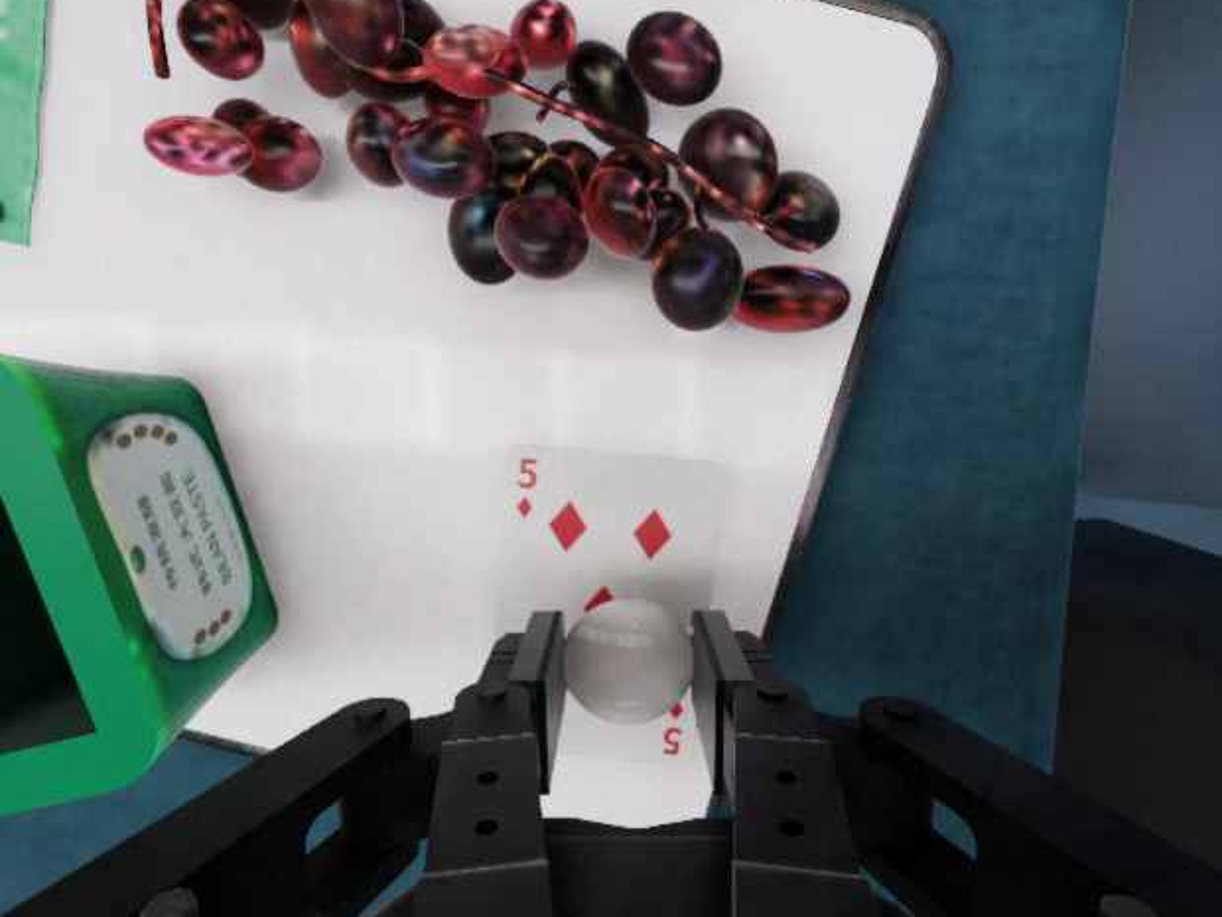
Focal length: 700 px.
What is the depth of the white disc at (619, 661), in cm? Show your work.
Actual span ≈ 2.8 cm
Edge pixels: (563, 661), (693, 661)
Span in the image = 693 - 563 = 130 px
Depth = focal length · actual span / span in the image = 700 · 2.8 / 130 = 15.1 cm
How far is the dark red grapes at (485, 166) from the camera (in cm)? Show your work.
Actual span ≈ 5.3 cm
Edge pixels: (458, 266), (532, 0)
Span in the image = √((532 - 458)² + (266 - 0)²) = 276 px
Depth = focal length · actual span / span in the image = 700 · 5.3 / 276 = 13.4 cm
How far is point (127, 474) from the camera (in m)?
0.14
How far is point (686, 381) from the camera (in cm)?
17.5
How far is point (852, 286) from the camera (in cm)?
17.0
